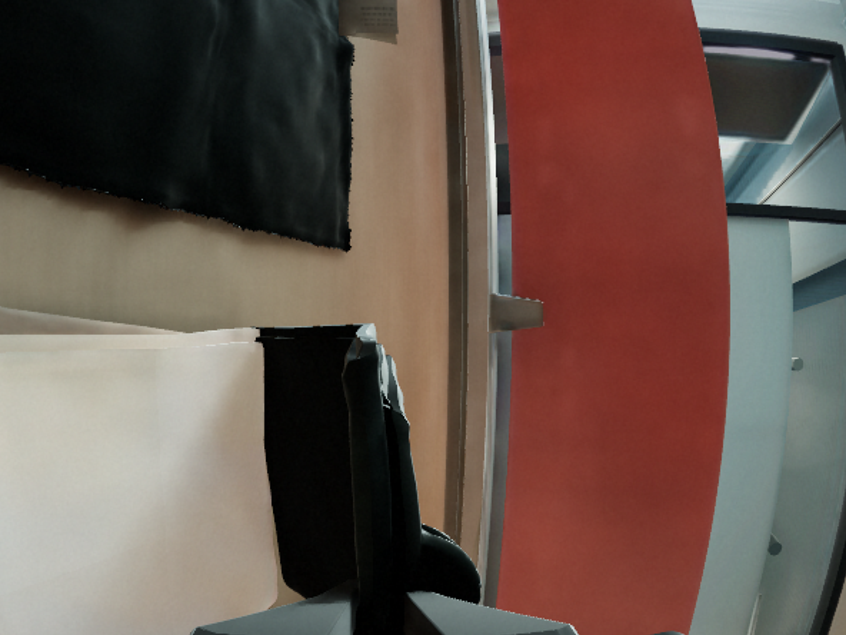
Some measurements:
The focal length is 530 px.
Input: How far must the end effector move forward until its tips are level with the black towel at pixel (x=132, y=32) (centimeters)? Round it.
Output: approximately 4 centimeters
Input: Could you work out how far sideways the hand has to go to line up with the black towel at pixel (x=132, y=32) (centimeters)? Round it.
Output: 9 centimeters to the left
